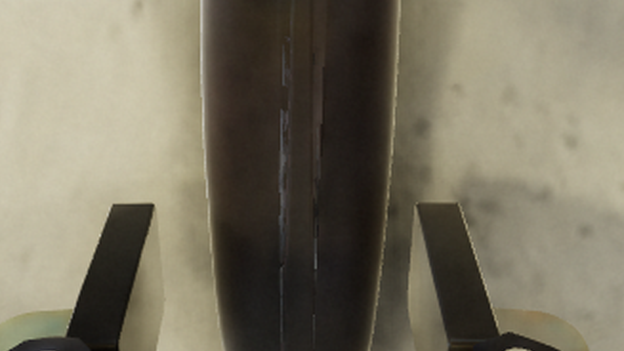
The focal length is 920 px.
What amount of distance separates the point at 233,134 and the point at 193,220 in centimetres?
3.3

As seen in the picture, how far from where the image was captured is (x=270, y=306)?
154mm

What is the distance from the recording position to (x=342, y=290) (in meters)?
0.15

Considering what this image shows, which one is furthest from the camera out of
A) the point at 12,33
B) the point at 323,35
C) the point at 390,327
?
the point at 390,327

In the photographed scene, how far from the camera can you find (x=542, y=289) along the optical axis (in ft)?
0.58

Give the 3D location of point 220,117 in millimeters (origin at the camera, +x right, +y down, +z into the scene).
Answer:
(-14, -9, 137)

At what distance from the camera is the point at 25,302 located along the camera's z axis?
174 millimetres

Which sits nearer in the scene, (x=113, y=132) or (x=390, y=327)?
(x=113, y=132)

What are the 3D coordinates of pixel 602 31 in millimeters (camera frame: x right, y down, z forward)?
(47, -23, 149)

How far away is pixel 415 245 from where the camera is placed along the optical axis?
0.15m

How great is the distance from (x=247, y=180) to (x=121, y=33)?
32 millimetres

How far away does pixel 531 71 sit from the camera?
0.500ft

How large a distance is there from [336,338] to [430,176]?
0.03m

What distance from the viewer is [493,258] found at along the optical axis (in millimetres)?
172

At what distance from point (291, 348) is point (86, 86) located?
0.183ft

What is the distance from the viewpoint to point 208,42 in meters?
0.13

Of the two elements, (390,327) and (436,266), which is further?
(390,327)

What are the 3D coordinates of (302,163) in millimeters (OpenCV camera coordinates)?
(-1, -2, 135)

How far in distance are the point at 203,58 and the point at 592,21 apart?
0.206 feet

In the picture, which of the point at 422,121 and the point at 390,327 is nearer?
the point at 422,121

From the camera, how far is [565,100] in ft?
0.51

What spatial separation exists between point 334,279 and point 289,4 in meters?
0.05

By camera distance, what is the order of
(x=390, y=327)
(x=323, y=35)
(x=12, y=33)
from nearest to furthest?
(x=323, y=35) < (x=12, y=33) < (x=390, y=327)
